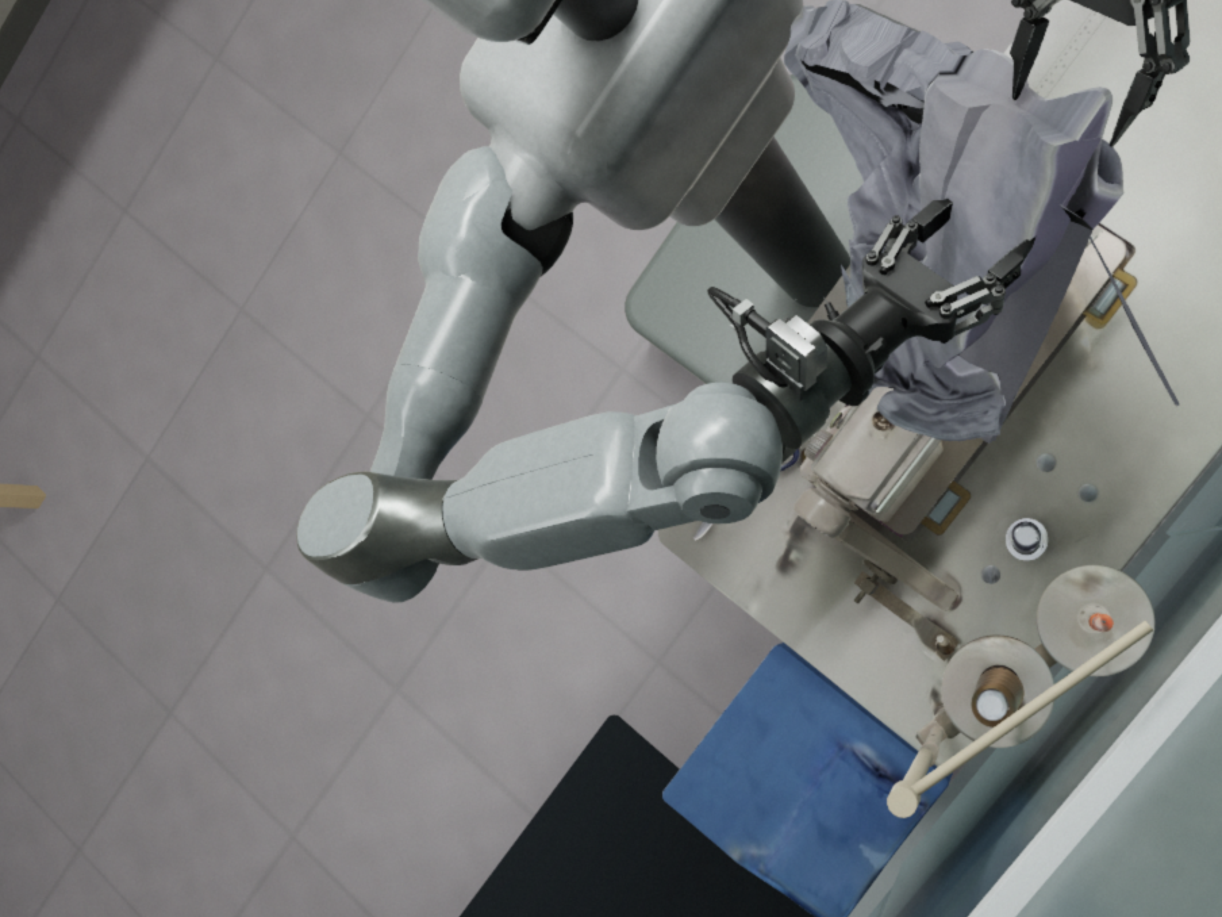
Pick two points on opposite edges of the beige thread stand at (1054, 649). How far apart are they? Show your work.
Actual span ≈ 31.5 cm
Edge pixels: (920, 746), (1142, 587)
Span in pixels = √((1142 - 920)² + (746 - 587)²) = 273 px
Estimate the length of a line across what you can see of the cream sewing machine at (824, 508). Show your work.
Actual span ≈ 6.6 cm
Edge pixels: (803, 492), (847, 525)
Span in pixels = √((847 - 803)² + (525 - 492)²) = 55 px
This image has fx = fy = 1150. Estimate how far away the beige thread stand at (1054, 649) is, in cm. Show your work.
Distance = focal length × actual span / span in pixels = 1150 × 31.5 / 273 = 132.7 cm
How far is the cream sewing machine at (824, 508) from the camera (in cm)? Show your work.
Distance = focal length × actual span / span in pixels = 1150 × 6.6 / 55 = 138.0 cm
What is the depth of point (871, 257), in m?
0.904
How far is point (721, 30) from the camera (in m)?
1.055
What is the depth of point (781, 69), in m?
1.274
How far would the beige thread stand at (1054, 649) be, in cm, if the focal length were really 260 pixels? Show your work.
Distance = focal length × actual span / span in pixels = 260 × 31.5 / 273 = 30.0 cm
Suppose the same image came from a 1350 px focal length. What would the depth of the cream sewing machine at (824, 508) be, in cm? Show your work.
Distance = focal length × actual span / span in pixels = 1350 × 6.6 / 55 = 162.0 cm
